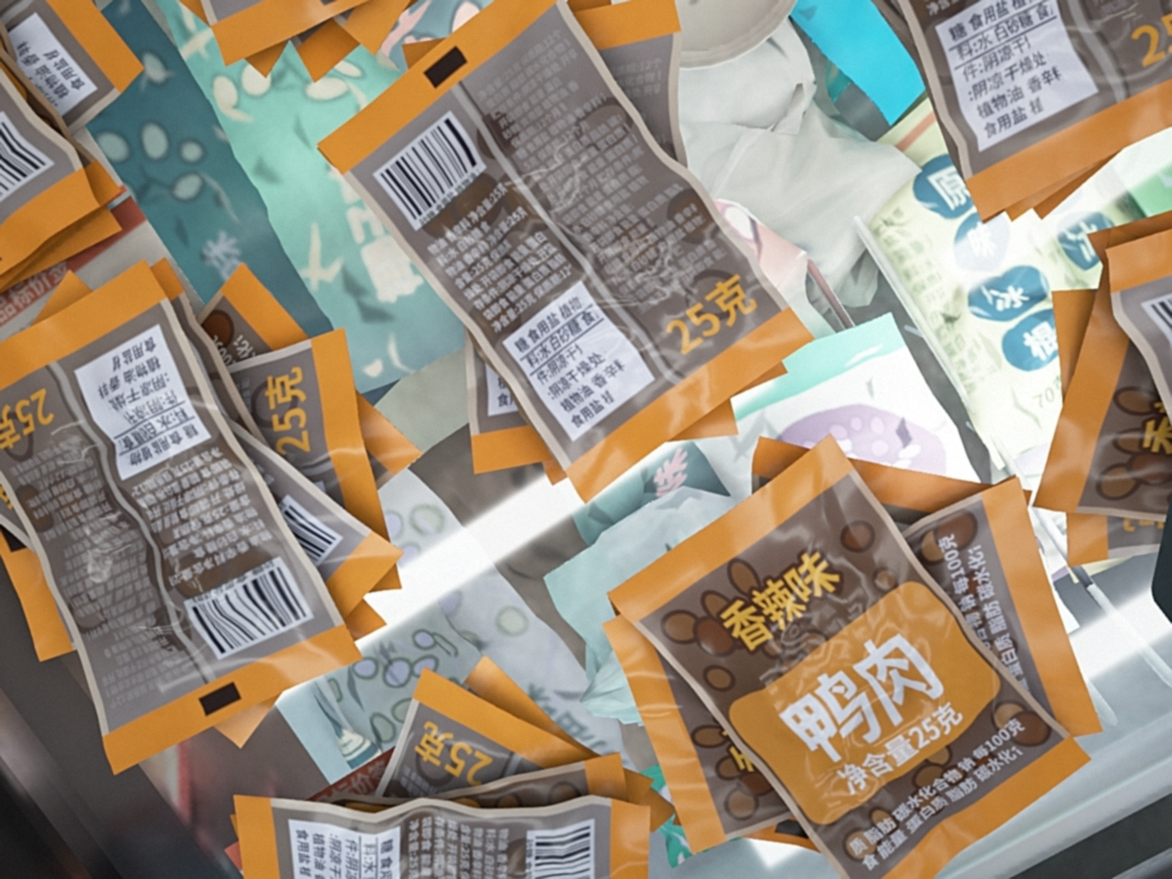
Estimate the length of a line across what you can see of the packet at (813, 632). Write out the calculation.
True size ≈ 11.3 cm
Endpoints: (720, 516), (978, 839)
Size in the image = √((978 − 720)² + (839 − 516)²) = 413 px
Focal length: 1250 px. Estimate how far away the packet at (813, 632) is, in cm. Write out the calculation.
Depth = focal length × true size / size in the image = 1250 × 11.3 / 413 = 34.2 cm
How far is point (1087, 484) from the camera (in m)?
0.325
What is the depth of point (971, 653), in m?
0.324
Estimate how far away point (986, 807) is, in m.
0.334
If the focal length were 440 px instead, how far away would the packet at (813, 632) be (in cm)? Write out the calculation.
Depth = focal length × true size / size in the image = 440 × 11.3 / 413 = 12.0 cm
